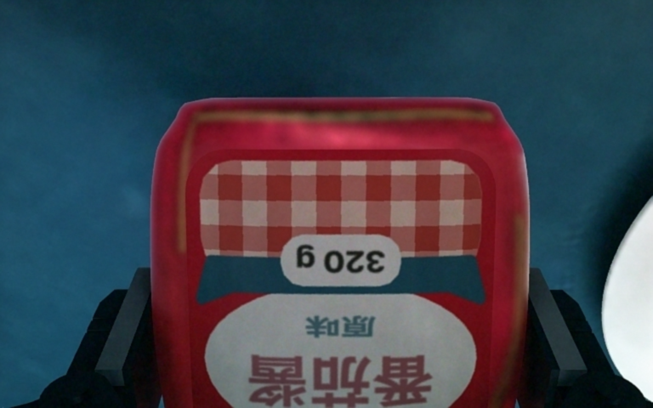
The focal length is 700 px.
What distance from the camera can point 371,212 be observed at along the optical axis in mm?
126

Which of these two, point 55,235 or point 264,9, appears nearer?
point 264,9

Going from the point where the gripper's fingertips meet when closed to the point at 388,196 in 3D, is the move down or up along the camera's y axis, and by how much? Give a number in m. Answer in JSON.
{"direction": "up", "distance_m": 0.022}

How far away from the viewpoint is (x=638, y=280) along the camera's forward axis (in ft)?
0.842

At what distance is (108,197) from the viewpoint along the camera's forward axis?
0.256 meters

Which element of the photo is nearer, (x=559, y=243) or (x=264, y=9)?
(x=264, y=9)

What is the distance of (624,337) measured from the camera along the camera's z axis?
0.276 m

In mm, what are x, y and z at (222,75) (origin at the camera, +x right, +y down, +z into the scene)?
(-33, -41, 223)

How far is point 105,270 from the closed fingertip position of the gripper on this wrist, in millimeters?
145

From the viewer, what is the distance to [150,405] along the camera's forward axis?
143 mm

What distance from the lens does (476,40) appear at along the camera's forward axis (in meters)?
0.215

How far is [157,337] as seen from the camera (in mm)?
141

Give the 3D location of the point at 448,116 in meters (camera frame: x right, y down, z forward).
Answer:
(0.023, -0.016, 0.128)

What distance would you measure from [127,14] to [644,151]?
7.00 inches

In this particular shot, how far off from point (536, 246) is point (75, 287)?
18.7cm

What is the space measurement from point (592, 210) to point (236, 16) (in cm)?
14.7

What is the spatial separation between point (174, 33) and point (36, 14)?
0.041m

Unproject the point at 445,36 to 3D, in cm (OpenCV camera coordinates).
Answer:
(3.7, -5.2, 21.4)

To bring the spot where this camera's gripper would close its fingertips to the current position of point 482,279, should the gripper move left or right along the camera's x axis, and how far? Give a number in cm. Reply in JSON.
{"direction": "right", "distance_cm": 2.7}

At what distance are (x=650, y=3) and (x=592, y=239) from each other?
0.095 metres

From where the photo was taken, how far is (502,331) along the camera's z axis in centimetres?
13.5

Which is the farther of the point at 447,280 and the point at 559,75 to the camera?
the point at 559,75

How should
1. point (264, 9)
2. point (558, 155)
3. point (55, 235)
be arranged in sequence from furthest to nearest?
point (55, 235), point (558, 155), point (264, 9)

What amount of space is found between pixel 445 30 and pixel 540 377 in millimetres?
117

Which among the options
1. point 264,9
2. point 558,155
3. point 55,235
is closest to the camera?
point 264,9

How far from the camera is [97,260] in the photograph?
277 mm

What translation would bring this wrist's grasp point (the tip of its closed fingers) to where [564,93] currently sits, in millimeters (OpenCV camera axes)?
(75, -57, 58)
